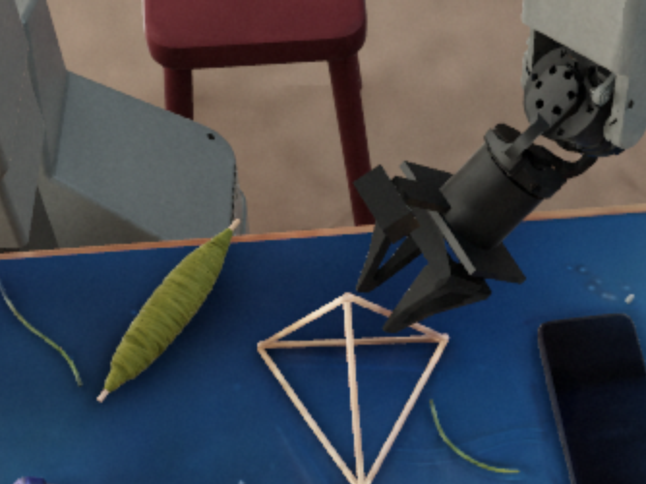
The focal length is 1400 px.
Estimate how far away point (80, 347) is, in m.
1.13
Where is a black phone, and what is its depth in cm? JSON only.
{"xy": [612, 432], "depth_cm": 110.5}
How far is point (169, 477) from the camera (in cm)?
108.2
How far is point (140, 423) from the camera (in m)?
1.10
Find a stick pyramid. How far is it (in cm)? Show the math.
Location: (443, 339)
Edges: (305, 420), (433, 330)
Span in pixels = sqrt((433 - 305)**2 + (420 - 330)**2) = 156 px
True span ~ 12.3 cm
Distance from the camera = focal length * true span / span in pixels = 1400 * 12.3 / 156 = 110.4 cm
